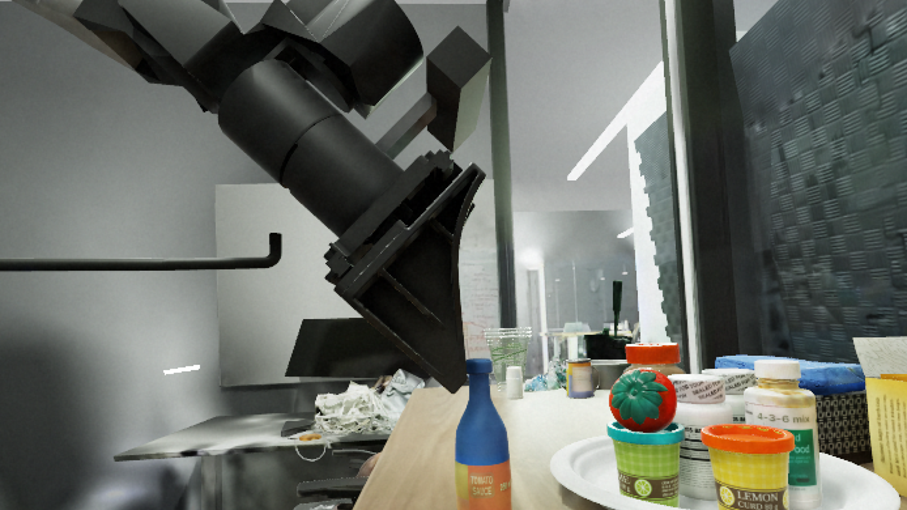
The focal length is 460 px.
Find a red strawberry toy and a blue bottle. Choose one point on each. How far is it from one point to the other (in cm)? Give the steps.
Red strawberry toy: pixel (630, 394), depth: about 30.3 cm
Blue bottle: pixel (472, 441), depth: about 25.8 cm
Difference in the image plane: about 10.7 cm
Depth difference = 30.3 - 25.8 = 4.5 cm
Distance = sqrt(difference in the image plane^2 + depth difference^2) = sqrt(10.7^2 + 4.5^2) = 11.6 cm
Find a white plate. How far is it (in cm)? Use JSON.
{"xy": [847, 500], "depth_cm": 28.4}
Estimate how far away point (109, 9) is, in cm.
24.2
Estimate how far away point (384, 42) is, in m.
0.26
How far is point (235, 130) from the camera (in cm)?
25.7
